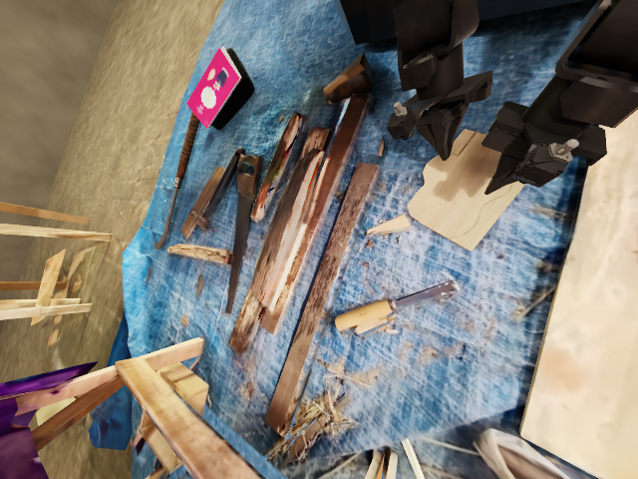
**distance from camera to the long dark plank seen at [344, 236]?**
44.8 cm

**Report the depth value at the weathered wooden plank seen at [282, 233].**
49.3 cm

**How far off is the pink booklet seen at [226, 76] from whoever took this picture?**
66.4 cm

**Where along the depth axis is the sickle seen at [190, 142], counting from the camera?**
86.9 cm

**Please determine how far apart the long dark plank seen at [344, 236] and the sickle seen at [190, 142] are.**
82.2 cm

**what is distance of the point at [358, 9] to the camera**
42.6 cm

**Distance of the point at [589, 465] from the lens?**
24.3 cm

**What's farther from the viewpoint: the point at [289, 281] or the point at [613, 473]?**
the point at [289, 281]

